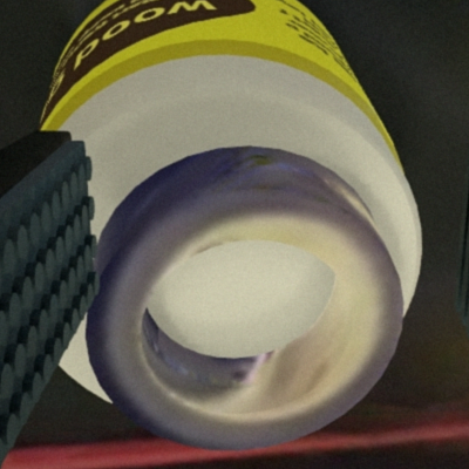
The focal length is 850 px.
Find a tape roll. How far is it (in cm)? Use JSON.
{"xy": [165, 396], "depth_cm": 15.0}
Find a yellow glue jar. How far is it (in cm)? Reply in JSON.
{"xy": [219, 0], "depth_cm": 17.4}
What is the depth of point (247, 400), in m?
0.157
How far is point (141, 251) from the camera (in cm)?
13.3
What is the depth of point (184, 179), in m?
0.137
